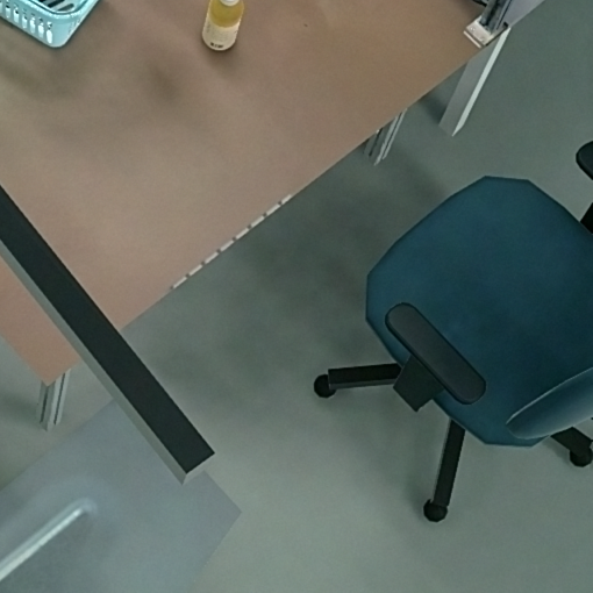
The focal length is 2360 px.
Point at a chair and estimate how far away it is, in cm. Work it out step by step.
Position in the image: (521, 276)
Edge pixels: (452, 194), (452, 488)
Span in the image = 488 - 194 = 294 px
True span: about 64.0 cm
Depth = focal length * true span / span in the image = 2360 * 64.0 / 294 = 513.7 cm
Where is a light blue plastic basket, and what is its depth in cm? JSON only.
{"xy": [44, 34], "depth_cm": 453.7}
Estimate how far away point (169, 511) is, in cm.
496.7
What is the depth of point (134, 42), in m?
4.602
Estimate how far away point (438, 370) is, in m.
4.443
